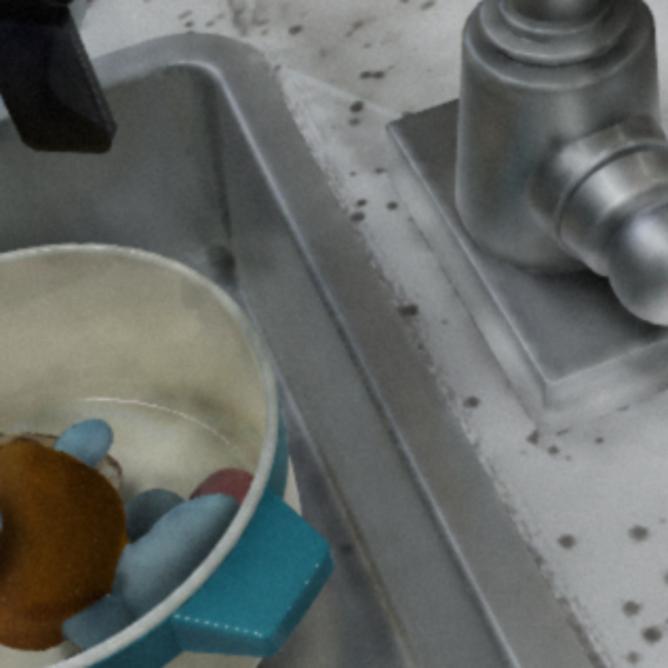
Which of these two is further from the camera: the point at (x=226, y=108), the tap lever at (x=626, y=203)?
the point at (x=226, y=108)
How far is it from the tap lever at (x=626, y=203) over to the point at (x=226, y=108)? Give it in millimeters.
146mm
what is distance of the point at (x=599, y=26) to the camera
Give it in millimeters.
259mm
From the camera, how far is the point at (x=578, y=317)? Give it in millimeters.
288mm
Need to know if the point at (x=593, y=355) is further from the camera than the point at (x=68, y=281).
no
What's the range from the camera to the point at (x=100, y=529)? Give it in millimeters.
309mm
